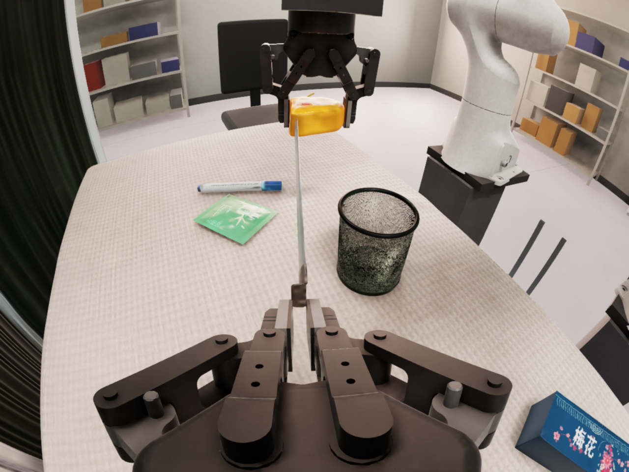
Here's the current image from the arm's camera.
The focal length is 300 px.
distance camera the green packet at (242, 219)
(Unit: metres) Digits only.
0.421
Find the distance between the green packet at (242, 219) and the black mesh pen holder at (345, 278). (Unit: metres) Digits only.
0.171
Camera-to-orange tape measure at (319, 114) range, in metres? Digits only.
0.322
